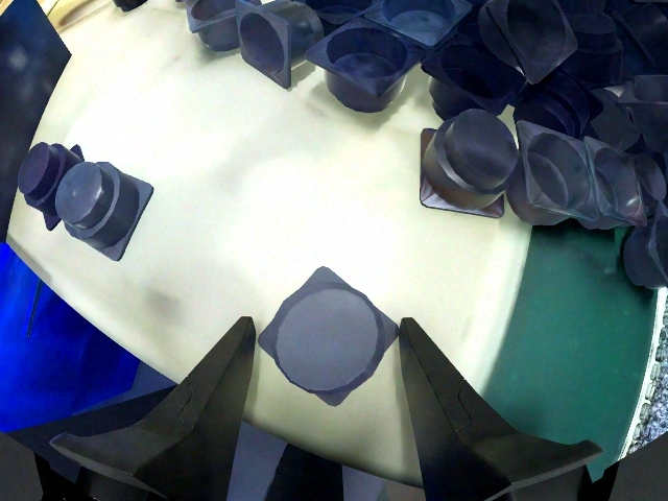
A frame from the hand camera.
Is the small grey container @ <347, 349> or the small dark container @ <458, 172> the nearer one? The small grey container
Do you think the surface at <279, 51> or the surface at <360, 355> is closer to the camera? The surface at <360, 355>
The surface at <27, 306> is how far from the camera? Around 29.4 cm
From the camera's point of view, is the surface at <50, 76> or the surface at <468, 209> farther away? The surface at <50, 76>
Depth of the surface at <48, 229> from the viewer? Around 13.4 cm
